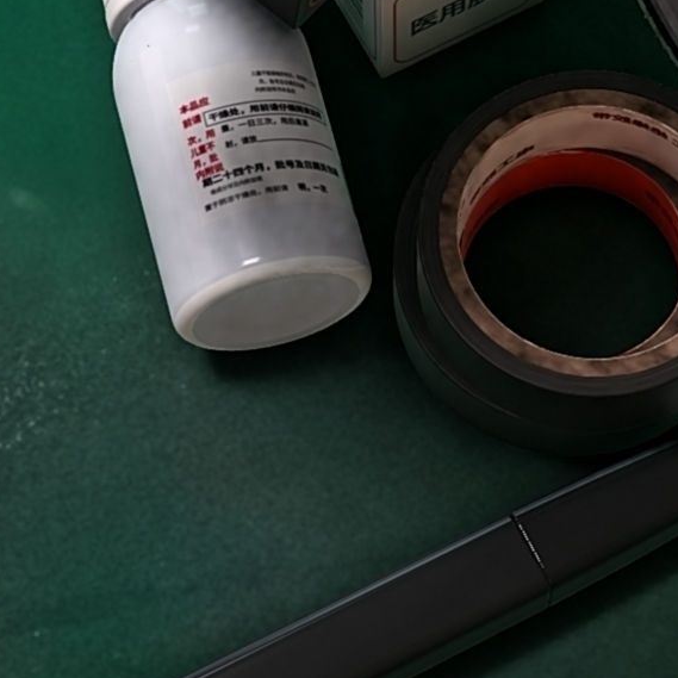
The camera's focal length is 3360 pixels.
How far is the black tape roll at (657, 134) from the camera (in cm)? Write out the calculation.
Actual size ≈ 6.2 cm
Edges: (593, 70), (593, 431)
Size in the image = 431 - 70 = 361 px
Depth = focal length * actual size / size in the image = 3360 * 6.2 / 361 = 57.7 cm
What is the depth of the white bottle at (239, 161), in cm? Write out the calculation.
Actual size ≈ 3.4 cm
Edges: (138, 188), (333, 137)
Size in the image = sqrt((333 - 138)^2 + (188 - 137)^2) = 202 px
Depth = focal length * actual size / size in the image = 3360 * 3.4 / 202 = 56.6 cm
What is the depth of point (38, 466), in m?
0.579
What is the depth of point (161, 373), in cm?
58.7
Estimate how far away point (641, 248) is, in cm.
60.2
